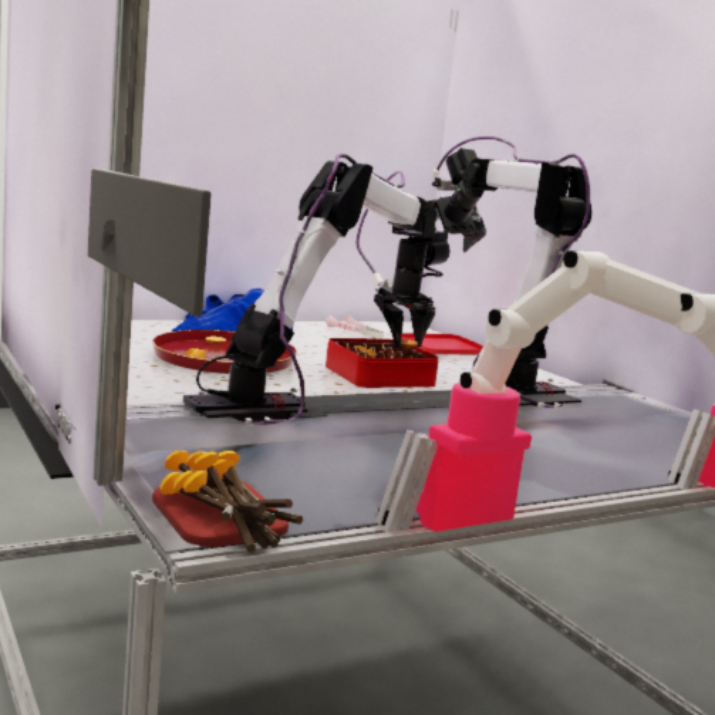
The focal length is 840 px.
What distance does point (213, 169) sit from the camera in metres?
2.116

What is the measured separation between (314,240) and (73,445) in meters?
0.518

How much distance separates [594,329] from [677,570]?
1.317 m

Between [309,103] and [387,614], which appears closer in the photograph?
[309,103]

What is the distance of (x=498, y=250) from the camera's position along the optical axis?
7.369 ft

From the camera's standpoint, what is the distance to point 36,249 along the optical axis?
152.2 cm

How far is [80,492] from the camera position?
9.656 feet

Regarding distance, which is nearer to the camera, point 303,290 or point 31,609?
point 303,290

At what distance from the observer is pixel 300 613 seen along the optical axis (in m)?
2.323

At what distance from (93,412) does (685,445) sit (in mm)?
859

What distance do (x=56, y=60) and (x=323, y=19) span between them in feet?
3.325

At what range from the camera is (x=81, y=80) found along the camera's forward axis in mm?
1159

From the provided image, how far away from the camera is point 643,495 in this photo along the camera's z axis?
1.238 meters

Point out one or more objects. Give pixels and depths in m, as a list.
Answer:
- red cookie box (354, 368): 1.676 m

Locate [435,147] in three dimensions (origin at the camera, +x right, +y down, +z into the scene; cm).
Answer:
(22.6, -60.9, 243.9)

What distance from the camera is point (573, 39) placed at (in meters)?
2.007

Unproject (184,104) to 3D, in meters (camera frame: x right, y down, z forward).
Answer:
(-0.423, -0.618, 2.039)

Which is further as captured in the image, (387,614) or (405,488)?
(387,614)
